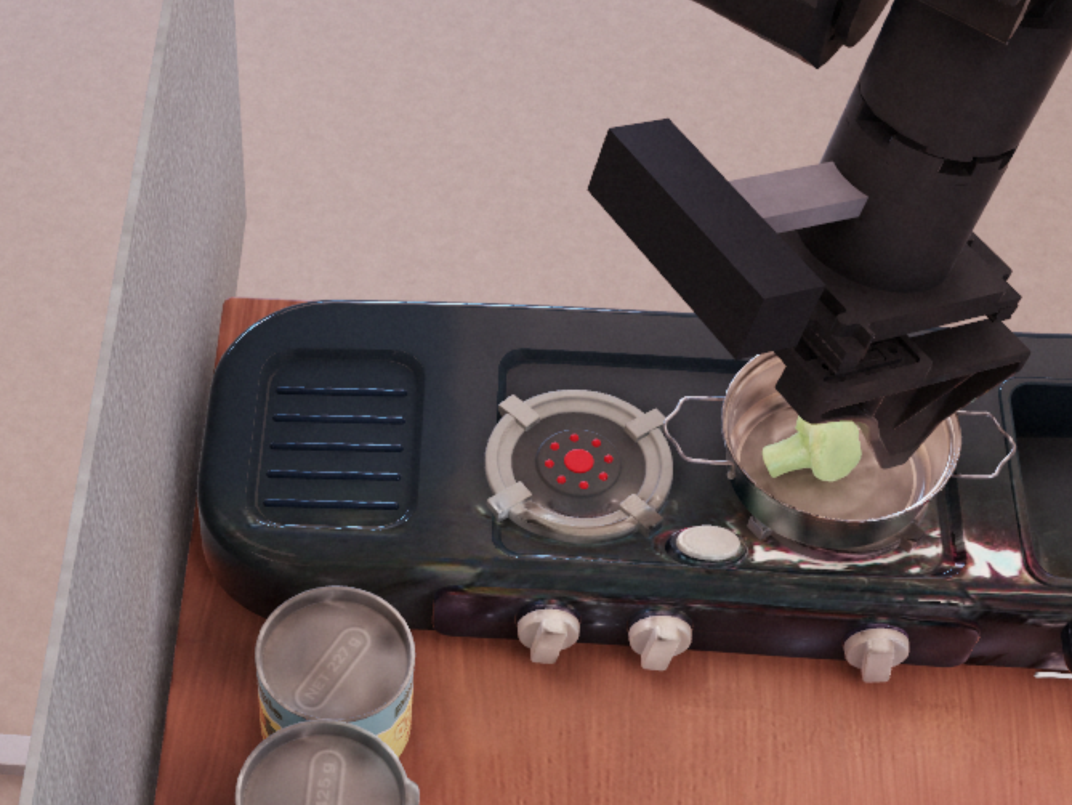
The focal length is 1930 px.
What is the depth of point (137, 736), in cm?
81.1
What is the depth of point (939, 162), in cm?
62.4
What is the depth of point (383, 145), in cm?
203.8
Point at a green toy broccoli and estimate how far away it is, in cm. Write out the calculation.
Pixel: (803, 449)
Edge pixels: (770, 445), (860, 451)
Size in pixels = √((860 - 770)² + (451 - 445)²) = 90 px
Real size ≈ 3.7 cm
Depth = focal length × real size / size in pixels = 1930 × 3.7 / 90 = 79.3 cm
